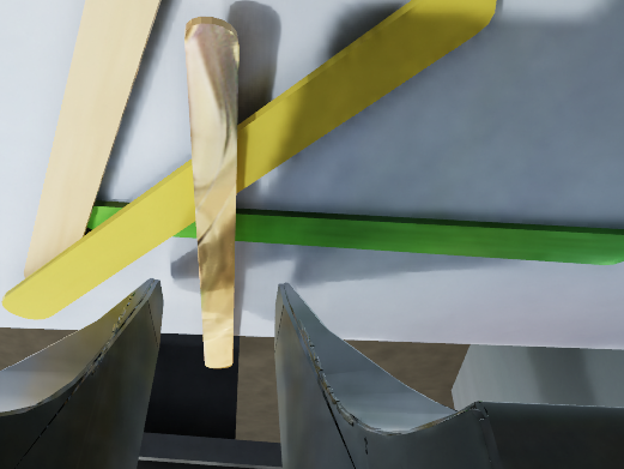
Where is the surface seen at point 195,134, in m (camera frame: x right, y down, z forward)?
(-0.022, -0.018, 0.102)

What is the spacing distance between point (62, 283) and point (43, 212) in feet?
0.077

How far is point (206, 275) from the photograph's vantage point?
5.57 inches

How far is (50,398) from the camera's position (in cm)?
6.7

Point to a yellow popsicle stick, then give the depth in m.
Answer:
[401, 34], 0.095 m

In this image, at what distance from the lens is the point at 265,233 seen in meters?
0.135

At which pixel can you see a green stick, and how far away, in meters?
[313, 223], 0.133 meters

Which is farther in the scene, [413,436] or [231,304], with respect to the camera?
[231,304]

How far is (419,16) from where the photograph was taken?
0.093m

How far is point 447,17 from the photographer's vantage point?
0.094m

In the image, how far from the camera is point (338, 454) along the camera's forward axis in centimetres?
7.1

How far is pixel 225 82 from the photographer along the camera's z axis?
0.306ft

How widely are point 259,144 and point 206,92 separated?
1.8 cm

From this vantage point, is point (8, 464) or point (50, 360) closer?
point (8, 464)

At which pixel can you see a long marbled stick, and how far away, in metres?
[218, 180], 0.113 metres

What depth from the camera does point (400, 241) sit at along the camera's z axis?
0.140 meters

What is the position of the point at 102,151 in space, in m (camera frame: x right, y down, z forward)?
(-0.042, -0.017, 0.109)

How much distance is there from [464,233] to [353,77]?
0.054 meters

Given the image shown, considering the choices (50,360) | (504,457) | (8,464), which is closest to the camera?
(504,457)

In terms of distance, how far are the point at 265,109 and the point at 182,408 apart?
0.787 ft
